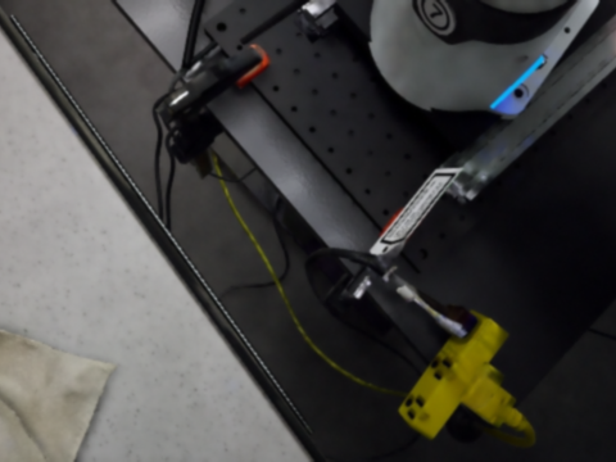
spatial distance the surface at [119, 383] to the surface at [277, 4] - 0.355 m.
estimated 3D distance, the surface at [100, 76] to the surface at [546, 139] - 1.122 m.
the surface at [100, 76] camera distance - 1.344 m.
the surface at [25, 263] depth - 0.436 m.
